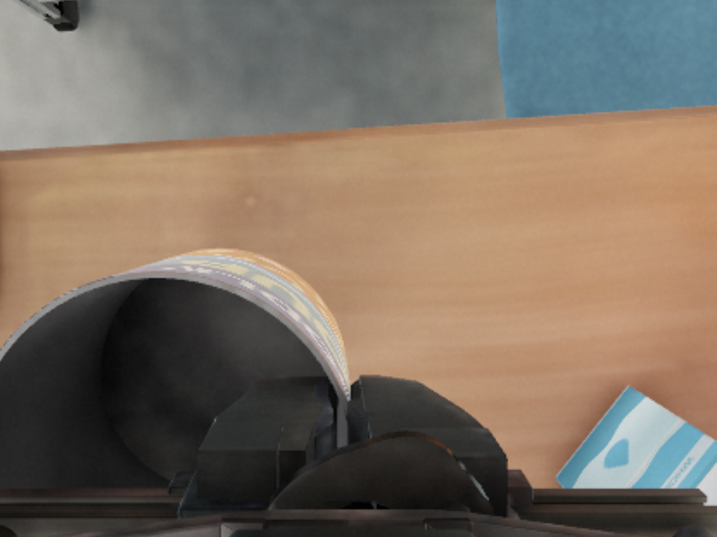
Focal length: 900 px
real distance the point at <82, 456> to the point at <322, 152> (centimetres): 12.4
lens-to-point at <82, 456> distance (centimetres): 19.2
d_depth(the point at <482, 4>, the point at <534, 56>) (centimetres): 46.5
